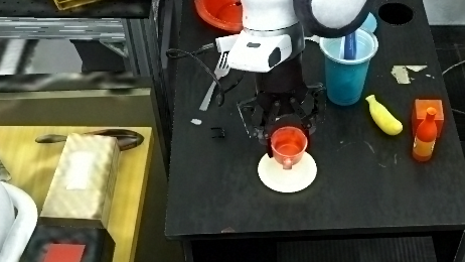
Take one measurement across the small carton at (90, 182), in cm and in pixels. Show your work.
True span ≈ 9.1 cm
Endpoints: (53, 176), (114, 187)
Span in the image = √((114 - 53)² + (187 - 176)²) = 62 px
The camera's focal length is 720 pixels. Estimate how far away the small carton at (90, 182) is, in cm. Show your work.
Depth = focal length · true span / span in the image = 720 · 9.1 / 62 = 105.7 cm
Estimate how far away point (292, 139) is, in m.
1.184
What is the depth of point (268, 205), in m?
1.152
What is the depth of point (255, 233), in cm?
112.1
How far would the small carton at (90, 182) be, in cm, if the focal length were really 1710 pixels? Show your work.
Depth = focal length · true span / span in the image = 1710 · 9.1 / 62 = 251.0 cm
